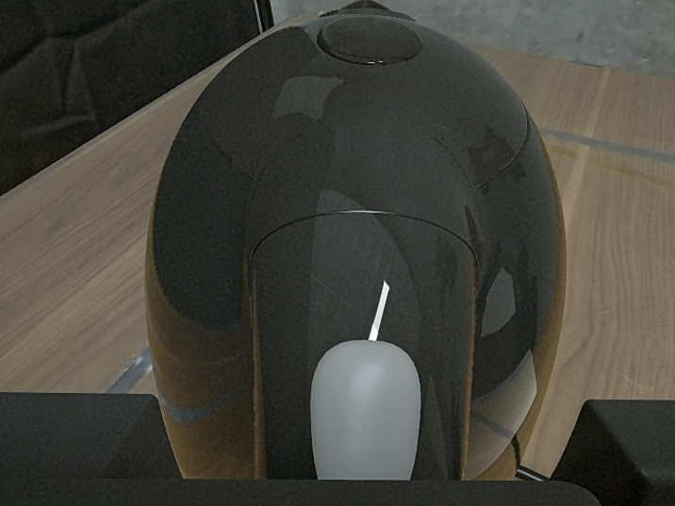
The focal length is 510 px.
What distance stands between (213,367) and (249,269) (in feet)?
0.115

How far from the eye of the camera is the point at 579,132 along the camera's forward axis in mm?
593

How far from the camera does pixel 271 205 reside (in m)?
0.101

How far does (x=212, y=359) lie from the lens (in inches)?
5.10

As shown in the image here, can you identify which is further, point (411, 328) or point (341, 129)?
point (341, 129)

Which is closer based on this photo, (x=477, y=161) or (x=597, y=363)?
(x=477, y=161)

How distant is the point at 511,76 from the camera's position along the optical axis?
2.306 ft

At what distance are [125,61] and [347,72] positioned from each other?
63.3cm

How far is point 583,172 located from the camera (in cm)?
53.4

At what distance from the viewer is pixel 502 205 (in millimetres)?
116

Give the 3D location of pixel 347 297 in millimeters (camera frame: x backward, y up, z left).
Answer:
(-83, -7, -2)

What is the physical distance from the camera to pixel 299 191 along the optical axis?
9.7 centimetres

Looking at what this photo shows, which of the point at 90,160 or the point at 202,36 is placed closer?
the point at 90,160

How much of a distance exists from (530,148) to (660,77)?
2.401 ft

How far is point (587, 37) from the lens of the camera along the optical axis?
715 millimetres

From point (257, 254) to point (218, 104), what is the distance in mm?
48

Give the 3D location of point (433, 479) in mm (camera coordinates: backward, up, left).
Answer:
(-77, -34, -14)

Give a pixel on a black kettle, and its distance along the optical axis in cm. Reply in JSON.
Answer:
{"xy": [333, 148], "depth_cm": 10.2}
